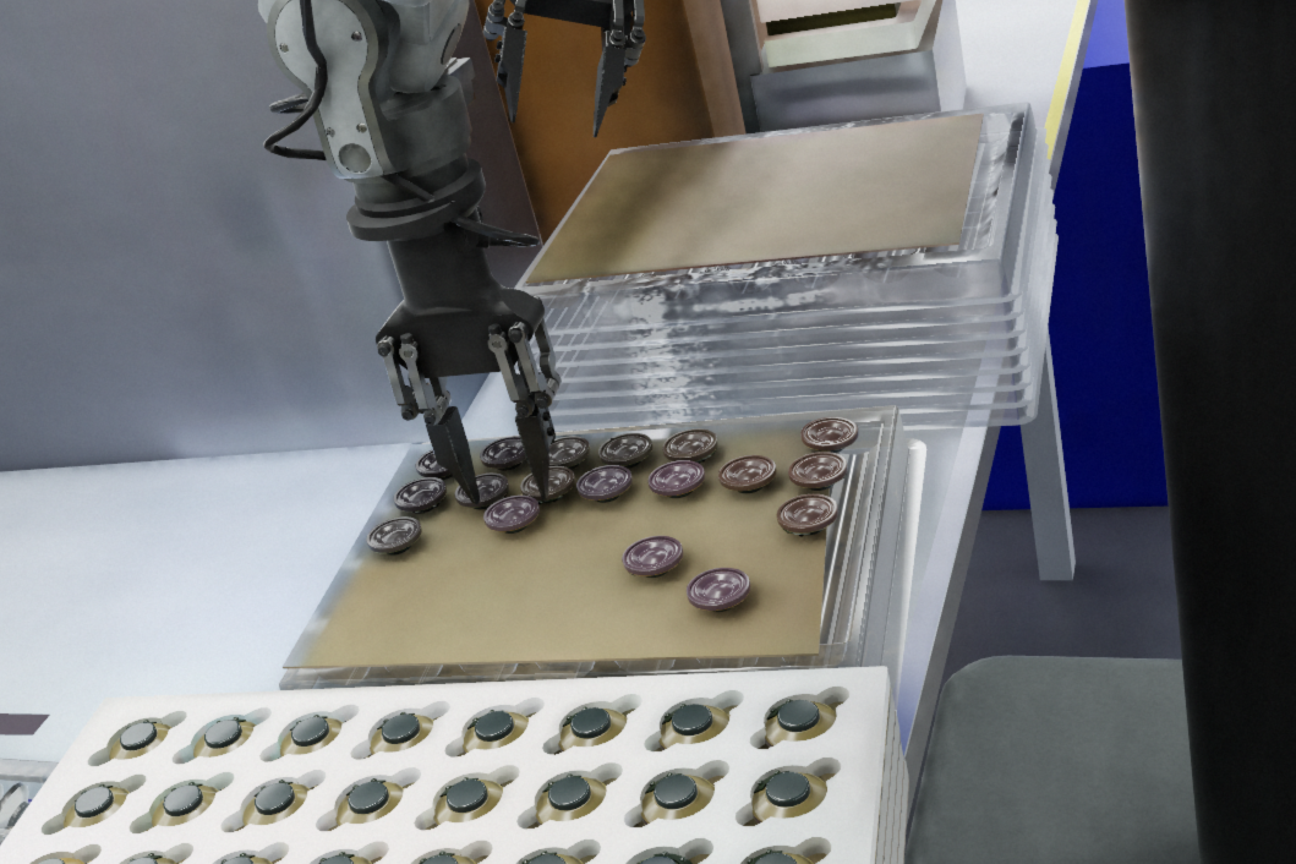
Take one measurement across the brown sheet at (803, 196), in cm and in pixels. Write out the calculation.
Actual size: about 27.8 cm
Edges: (563, 224), (971, 178)
Apparent size = sqrt((971 - 563)^2 + (224 - 178)^2) = 411 px
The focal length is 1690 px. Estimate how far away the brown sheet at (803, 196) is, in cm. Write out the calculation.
Distance from the camera = focal length * actual size / apparent size = 1690 * 27.8 / 411 = 114.3 cm
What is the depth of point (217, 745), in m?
0.80
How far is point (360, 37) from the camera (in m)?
0.80
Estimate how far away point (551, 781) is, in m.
0.72
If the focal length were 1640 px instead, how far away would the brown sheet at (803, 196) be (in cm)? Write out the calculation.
Distance from the camera = focal length * actual size / apparent size = 1640 * 27.8 / 411 = 110.9 cm
